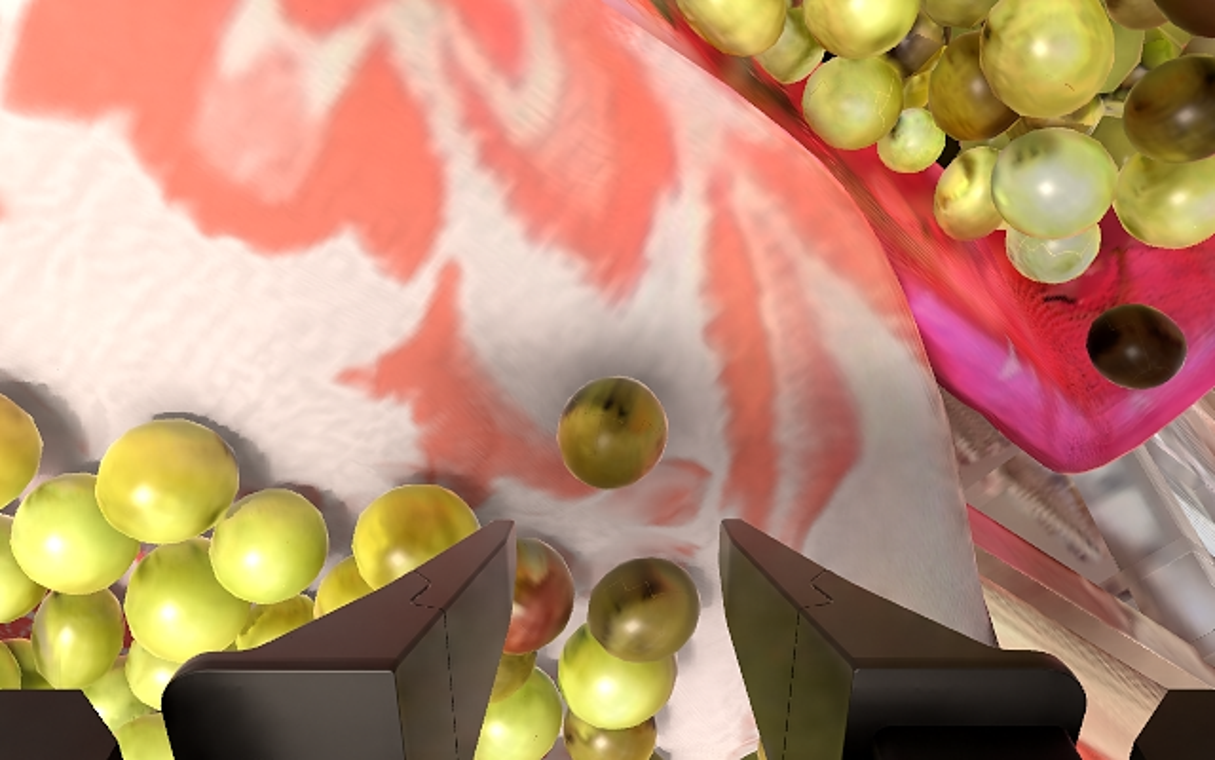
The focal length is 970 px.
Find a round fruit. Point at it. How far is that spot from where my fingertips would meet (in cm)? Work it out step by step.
Where the fingertips would meet: pixel (617, 534), depth ≈ 19.1 cm
Round fruit: pixel (623, 441), depth ≈ 22.2 cm
Ahead = object depth - fingertip depth = 22.2 - 19.1 = 3.1 cm
Right of the fingertips ≈ 0.2 cm
Down from the fingertips ≈ -1.6 cm
Distance = √(ahead² + right² + down²) = √(3.1² + 0.2² + (-1.6)²) = 3.5 cm
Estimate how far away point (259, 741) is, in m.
0.120
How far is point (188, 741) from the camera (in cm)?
12.0
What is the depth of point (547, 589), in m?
0.262
